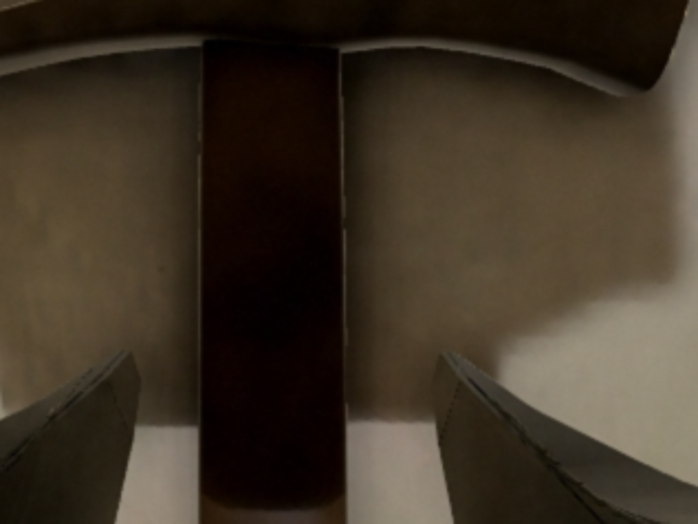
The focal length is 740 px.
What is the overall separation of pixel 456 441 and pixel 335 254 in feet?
0.137

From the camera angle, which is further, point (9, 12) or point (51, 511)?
point (9, 12)

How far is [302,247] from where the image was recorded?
14.3 cm

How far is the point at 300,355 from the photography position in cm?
14.6

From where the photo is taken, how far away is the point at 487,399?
0.117m

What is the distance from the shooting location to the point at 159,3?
12.9 centimetres

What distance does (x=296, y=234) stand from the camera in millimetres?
142

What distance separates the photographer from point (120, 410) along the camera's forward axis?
13.4 cm

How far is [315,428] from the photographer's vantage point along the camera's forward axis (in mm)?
149

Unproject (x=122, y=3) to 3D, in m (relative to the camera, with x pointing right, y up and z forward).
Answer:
(-0.040, 0.046, 0.128)

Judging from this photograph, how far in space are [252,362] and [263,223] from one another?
0.028 m

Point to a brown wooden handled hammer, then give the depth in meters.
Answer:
(258, 243), 0.142 meters

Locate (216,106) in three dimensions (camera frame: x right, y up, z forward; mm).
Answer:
(-25, 29, 138)

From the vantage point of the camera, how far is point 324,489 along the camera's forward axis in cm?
15.1

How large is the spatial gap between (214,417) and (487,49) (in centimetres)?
8.9

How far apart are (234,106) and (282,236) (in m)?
0.026

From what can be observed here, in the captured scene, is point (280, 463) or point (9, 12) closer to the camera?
point (9, 12)
